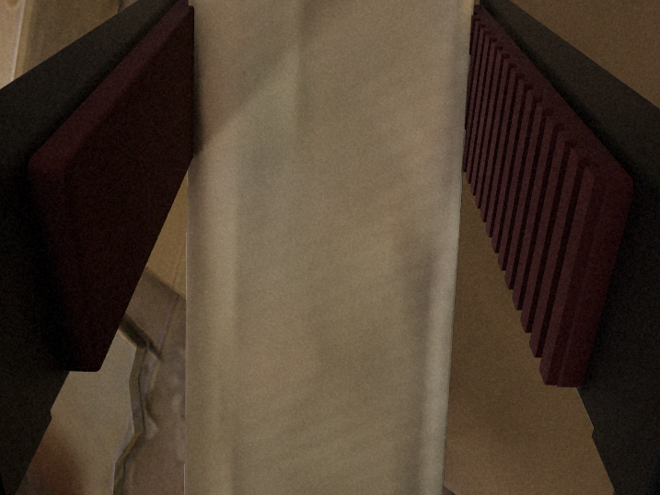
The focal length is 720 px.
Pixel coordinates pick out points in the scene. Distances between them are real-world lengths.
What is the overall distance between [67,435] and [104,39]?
34.2cm

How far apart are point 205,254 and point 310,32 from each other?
0.124ft

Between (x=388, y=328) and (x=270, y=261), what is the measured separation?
2.2 centimetres

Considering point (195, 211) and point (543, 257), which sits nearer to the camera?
point (543, 257)

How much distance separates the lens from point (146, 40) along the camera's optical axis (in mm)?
90

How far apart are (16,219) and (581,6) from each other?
0.180 metres

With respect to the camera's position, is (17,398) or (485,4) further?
(485,4)

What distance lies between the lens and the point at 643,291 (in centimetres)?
5.5

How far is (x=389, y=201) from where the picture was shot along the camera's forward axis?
4.43 inches

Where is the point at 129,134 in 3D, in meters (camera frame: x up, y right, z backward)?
(0.012, -0.021, -0.074)

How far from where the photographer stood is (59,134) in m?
0.061

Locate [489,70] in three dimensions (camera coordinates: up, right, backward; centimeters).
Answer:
(2.3, 2.1, -9.6)

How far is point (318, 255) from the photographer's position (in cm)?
11.4

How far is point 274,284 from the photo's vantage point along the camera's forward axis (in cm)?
11.4

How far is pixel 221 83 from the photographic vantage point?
0.360 feet

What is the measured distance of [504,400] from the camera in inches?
9.23

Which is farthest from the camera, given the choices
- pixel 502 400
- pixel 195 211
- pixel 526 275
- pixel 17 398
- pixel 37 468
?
pixel 37 468

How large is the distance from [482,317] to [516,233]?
0.517 feet

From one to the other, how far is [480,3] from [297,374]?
67 mm

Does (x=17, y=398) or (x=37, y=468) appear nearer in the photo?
(x=17, y=398)

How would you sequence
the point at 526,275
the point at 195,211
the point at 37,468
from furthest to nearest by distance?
the point at 37,468, the point at 195,211, the point at 526,275

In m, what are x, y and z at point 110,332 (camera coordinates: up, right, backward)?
(-0.008, -0.021, -0.070)

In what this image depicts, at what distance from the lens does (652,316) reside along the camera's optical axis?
0.053 metres
